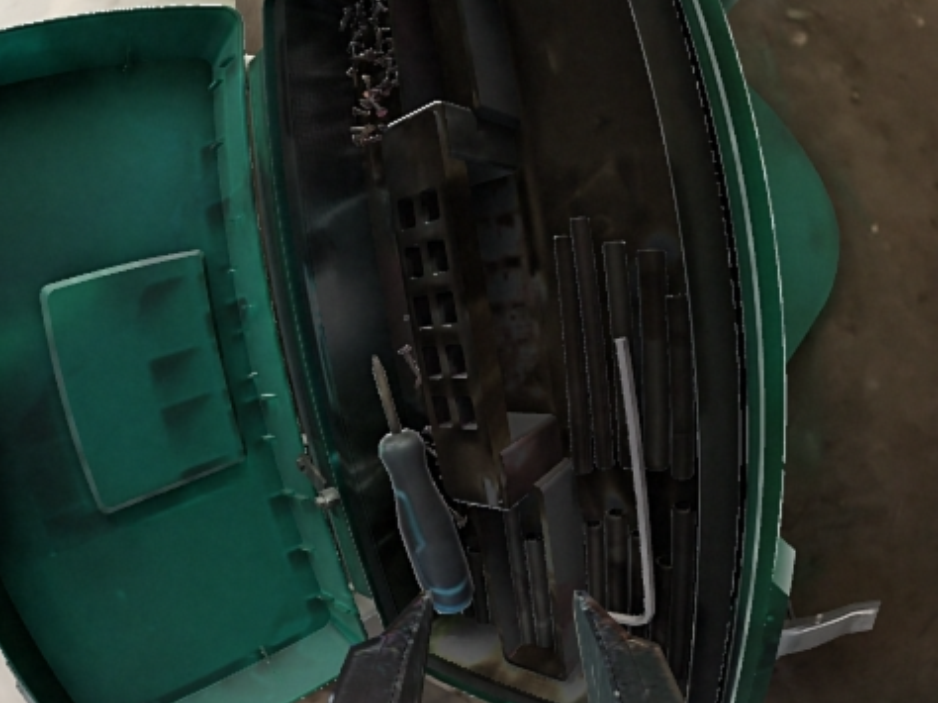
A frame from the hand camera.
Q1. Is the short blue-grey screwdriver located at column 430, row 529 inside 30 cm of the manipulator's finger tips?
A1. yes

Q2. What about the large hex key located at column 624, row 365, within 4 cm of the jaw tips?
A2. no

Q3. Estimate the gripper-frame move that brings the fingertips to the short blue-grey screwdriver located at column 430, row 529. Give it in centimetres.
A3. 3.7 left / 4.1 down / 12.3 forward

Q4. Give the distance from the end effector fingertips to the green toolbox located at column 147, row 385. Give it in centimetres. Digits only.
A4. 23.4

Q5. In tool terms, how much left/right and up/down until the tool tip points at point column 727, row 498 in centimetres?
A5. 7.3 right / 1.6 up

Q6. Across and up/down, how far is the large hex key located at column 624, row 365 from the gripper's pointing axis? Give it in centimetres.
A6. 4.6 right / 5.4 up

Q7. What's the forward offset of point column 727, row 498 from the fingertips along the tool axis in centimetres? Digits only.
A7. 2.6

